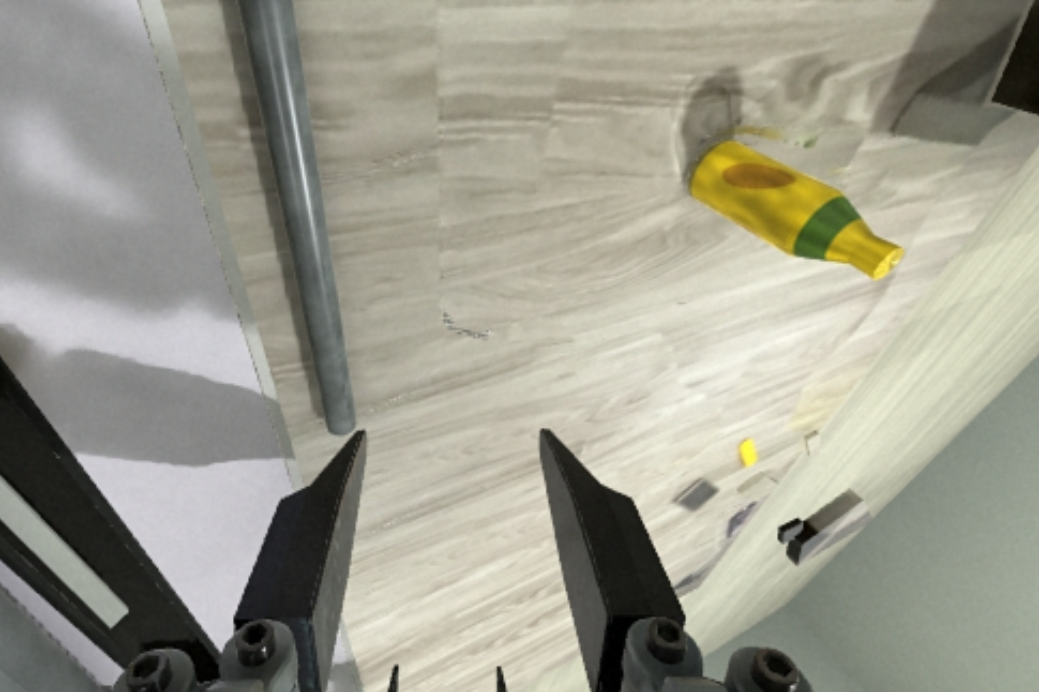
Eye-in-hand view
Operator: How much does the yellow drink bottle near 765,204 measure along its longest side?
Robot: Approximately 14.3 centimetres
